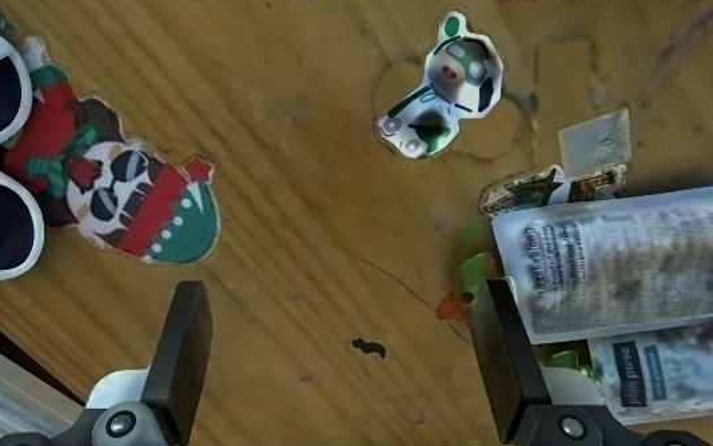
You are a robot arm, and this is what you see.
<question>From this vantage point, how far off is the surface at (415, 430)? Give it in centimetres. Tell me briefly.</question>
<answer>Somewhere near 31.6 cm.</answer>
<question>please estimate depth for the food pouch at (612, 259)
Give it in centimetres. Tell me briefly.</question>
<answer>Roughly 24.7 cm from the viewpoint.</answer>
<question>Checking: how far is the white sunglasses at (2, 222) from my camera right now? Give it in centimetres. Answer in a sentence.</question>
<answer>It's 23.6 cm away.</answer>
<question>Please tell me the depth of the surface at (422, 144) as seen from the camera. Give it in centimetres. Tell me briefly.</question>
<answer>Approximately 24.1 cm.</answer>
